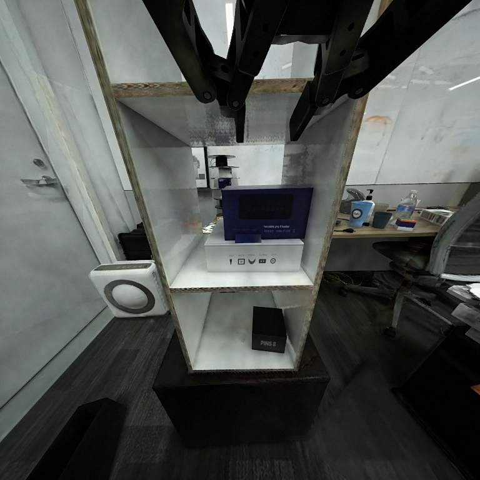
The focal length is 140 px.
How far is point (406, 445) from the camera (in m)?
0.57
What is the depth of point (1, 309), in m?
0.69
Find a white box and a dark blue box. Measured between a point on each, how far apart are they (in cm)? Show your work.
White box: pixel (220, 254), depth ≈ 30.6 cm
Dark blue box: pixel (264, 219), depth ≈ 29.5 cm
Gap across the image ≈ 11.7 cm
Depth gap = 30.6 - 29.5 = 1.1 cm
Total distance = sqrt(gap across the image^2 + depth gap^2) = sqrt(11.7^2 + 1.1^2) = 11.8 cm
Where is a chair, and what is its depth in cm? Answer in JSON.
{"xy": [457, 247], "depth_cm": 66.6}
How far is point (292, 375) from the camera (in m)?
0.40
